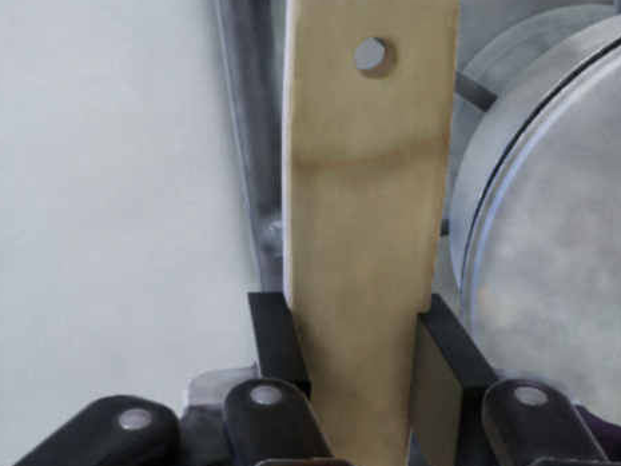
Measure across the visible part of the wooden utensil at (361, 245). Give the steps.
True span ≈ 2.7 cm
Endpoints: (283, 241), (437, 250)
Apparent span = √((437 - 283)² + (250 - 241)²) = 154 px
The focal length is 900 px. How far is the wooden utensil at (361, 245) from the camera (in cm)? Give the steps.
Distance from the camera = focal length · true span / apparent span = 900 · 2.7 / 154 = 15.8 cm
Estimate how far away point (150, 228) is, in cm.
33.9
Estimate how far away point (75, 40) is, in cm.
31.8
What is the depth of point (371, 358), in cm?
16.3
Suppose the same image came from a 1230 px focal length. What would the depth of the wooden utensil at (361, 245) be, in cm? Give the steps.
Distance from the camera = focal length · true span / apparent span = 1230 · 2.7 / 154 = 21.6 cm
